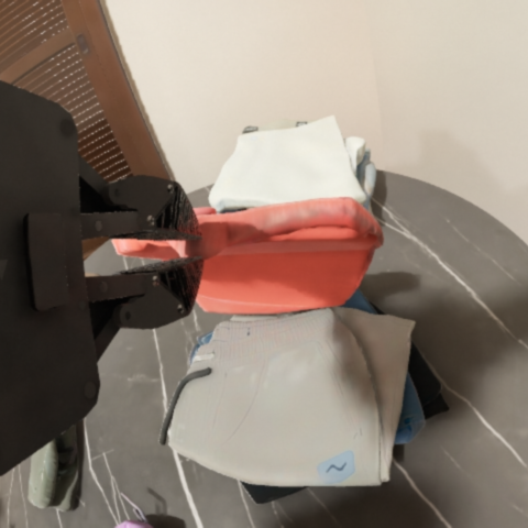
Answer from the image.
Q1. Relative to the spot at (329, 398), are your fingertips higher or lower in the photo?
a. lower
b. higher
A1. b.

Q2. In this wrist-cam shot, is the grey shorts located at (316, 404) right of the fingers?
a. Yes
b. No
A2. a.

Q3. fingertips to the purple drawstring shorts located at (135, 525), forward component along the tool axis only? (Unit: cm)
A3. 2.2 cm

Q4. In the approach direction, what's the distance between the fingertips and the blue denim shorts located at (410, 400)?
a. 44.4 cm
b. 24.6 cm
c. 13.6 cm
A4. c.

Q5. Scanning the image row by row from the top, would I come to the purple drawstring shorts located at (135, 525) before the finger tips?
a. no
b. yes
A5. a.

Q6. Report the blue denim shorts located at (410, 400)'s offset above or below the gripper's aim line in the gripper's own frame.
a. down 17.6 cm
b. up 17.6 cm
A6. a.

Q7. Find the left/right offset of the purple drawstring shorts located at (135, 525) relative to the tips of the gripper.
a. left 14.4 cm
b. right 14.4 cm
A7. a.

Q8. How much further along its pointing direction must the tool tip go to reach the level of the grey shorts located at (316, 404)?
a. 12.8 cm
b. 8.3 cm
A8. a.

